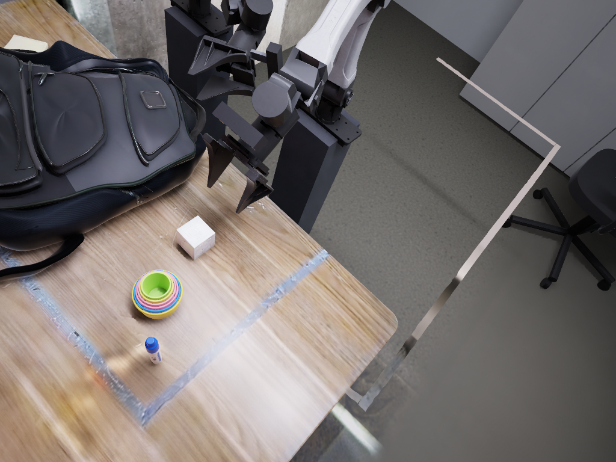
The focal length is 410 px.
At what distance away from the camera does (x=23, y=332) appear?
693 mm

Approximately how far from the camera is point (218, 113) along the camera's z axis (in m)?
0.64

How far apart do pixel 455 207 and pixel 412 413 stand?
1.11 metres

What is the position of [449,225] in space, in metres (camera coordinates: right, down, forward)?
(0.743, -0.030, 2.172)

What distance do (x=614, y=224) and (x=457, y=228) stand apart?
672mm

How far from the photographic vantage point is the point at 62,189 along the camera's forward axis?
71.4 centimetres

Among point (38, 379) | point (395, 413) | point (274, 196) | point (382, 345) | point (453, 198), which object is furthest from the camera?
point (453, 198)

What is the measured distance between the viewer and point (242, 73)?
883mm

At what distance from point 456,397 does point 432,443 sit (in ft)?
0.70

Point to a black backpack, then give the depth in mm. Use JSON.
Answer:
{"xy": [55, 132], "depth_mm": 741}

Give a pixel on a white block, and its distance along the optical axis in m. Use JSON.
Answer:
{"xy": [196, 237], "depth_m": 0.794}

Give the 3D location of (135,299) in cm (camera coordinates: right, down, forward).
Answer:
(-29.8, 11.8, 71.4)

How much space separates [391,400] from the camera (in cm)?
164.7

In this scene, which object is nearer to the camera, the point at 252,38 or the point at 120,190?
the point at 120,190

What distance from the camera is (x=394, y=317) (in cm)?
86.4

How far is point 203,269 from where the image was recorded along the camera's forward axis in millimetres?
820

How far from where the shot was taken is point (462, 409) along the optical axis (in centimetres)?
169.2

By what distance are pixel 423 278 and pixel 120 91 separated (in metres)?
1.55

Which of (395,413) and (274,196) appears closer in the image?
(274,196)
